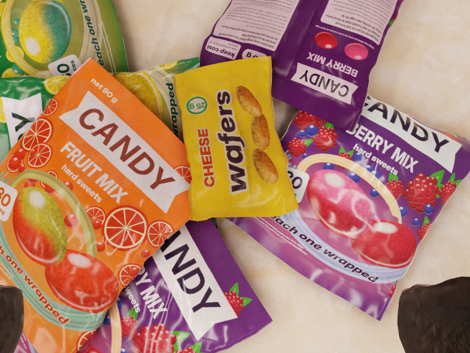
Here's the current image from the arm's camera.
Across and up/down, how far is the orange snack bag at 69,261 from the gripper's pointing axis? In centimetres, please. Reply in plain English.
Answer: It's 9 centimeters to the left and 10 centimeters down in the gripper's frame.
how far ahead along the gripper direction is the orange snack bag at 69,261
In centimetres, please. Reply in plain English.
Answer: Approximately 15 centimeters.
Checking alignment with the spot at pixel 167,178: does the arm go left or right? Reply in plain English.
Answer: Left!
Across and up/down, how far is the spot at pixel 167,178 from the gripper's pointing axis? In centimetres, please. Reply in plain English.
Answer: The in-plane displacement from the gripper axis to the spot at pixel 167,178 amounts to 4 centimeters to the left and 6 centimeters down.
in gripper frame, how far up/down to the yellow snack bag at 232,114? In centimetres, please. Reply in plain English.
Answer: You'd move 3 centimeters down.
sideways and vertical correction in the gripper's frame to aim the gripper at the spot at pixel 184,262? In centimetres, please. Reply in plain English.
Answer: To line the gripper up with the spot at pixel 184,262 in its own frame, it should move 3 centimeters to the left and 11 centimeters down.
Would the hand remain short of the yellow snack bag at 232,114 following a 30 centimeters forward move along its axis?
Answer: No.
